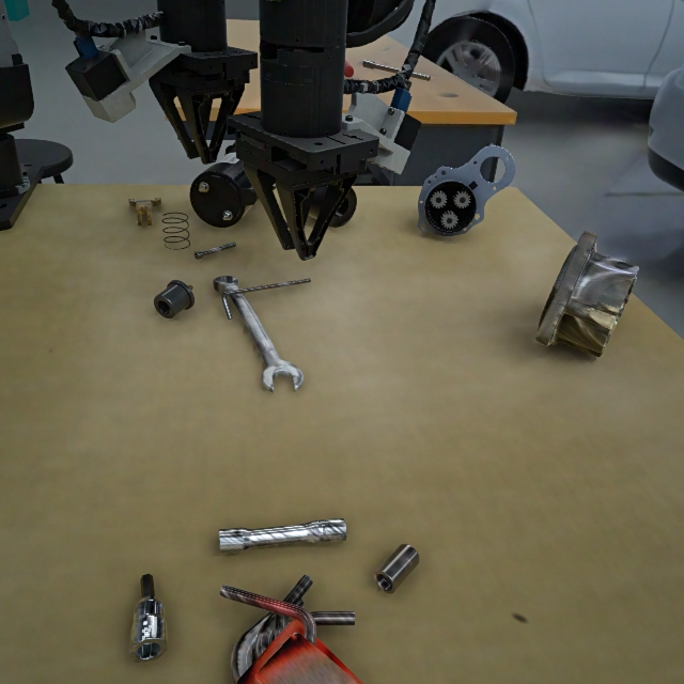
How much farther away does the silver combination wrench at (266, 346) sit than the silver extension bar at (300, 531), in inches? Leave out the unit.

6.0

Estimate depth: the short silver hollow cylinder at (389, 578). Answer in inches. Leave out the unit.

12.3

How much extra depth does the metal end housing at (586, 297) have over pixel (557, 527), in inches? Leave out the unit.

4.5

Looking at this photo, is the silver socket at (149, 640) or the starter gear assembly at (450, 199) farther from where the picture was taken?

starter gear assembly

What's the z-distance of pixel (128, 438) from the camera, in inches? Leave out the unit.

15.9

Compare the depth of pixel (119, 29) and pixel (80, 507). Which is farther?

pixel (119, 29)

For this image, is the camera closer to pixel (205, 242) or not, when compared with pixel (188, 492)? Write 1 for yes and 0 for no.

0

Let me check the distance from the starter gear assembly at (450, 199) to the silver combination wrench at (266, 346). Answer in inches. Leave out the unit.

12.6

